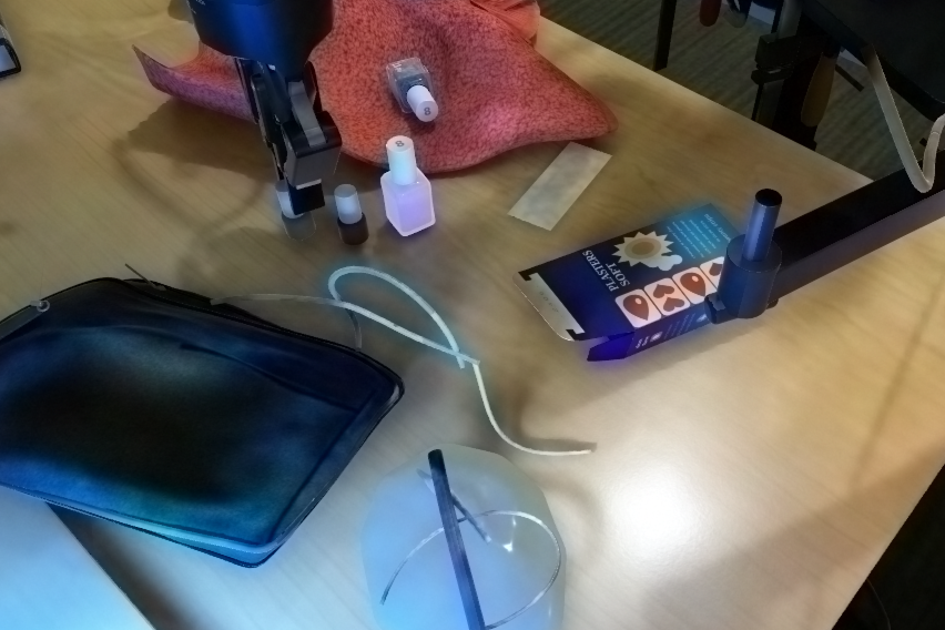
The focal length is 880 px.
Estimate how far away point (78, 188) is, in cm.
64.0
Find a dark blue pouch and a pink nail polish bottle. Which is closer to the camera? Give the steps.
Dark blue pouch: at (85, 412), depth ≈ 45.7 cm
Pink nail polish bottle: at (403, 205), depth ≈ 59.1 cm
Comparison: 45.7 < 59.1
Answer: dark blue pouch
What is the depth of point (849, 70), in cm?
203.0
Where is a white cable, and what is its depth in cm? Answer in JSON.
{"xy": [343, 305], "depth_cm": 52.2}
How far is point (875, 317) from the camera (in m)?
0.573
